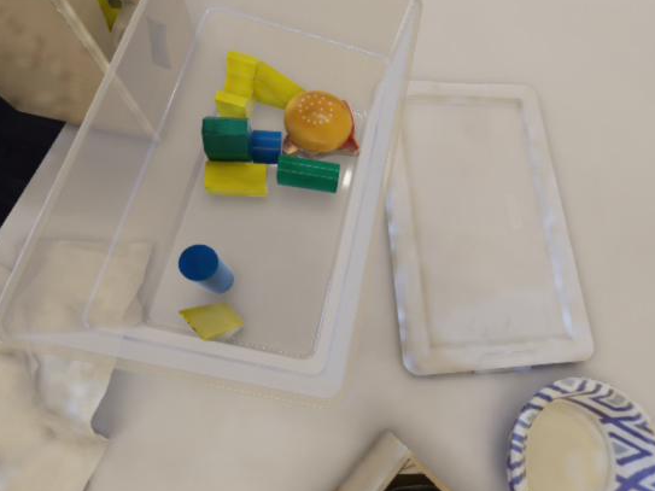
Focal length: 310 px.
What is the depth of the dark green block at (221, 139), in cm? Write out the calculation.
Actual size ≈ 4.3 cm
Opposite edges: (202, 139), (250, 139)
Size in pixels = 250 - 202 = 48 px
Depth = focal length * actual size / size in pixels = 310 * 4.3 / 48 = 27.8 cm
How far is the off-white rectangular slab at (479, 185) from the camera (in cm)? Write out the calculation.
Actual size ≈ 33.2 cm
Opposite edges: (468, 84), (500, 373)
Size in pixels = sqrt((500 - 468)^2 + (373 - 84)^2) = 291 px
Depth = focal length * actual size / size in pixels = 310 * 33.2 / 291 = 35.4 cm
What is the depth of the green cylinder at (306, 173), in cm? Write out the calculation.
Actual size ≈ 5.9 cm
Opposite edges: (277, 169), (338, 178)
Size in pixels = sqrt((338 - 277)^2 + (178 - 169)^2) = 62 px
Depth = focal length * actual size / size in pixels = 310 * 5.9 / 62 = 29.5 cm
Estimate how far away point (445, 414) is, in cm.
29.8
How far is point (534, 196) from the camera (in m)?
0.354
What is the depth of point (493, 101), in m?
0.373
